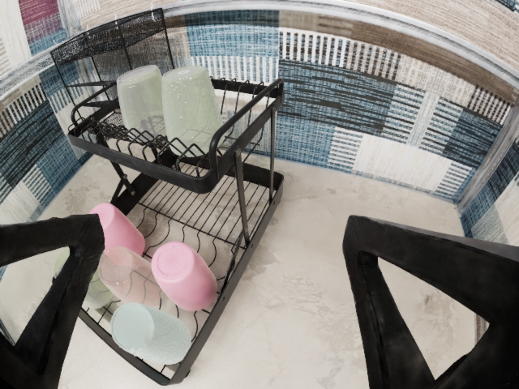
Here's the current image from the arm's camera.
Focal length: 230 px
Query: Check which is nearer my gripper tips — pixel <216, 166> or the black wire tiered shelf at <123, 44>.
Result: Pixel <216, 166>
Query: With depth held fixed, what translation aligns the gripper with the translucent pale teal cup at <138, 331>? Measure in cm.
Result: Left: 11.2 cm, down: 16.6 cm
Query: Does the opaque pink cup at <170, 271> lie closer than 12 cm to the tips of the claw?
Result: Nope
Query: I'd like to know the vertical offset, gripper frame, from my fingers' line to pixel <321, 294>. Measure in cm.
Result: Down: 24.7 cm
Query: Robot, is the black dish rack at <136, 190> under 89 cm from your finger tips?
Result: Yep
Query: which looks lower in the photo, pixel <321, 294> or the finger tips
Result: Pixel <321, 294>
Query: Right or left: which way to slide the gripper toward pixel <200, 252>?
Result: Left
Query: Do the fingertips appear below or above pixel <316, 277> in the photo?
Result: Above
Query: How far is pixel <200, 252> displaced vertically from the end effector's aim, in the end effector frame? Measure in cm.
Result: Down: 21.3 cm
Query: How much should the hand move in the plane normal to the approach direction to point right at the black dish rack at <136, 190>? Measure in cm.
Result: Left: 24.6 cm, down: 12.1 cm
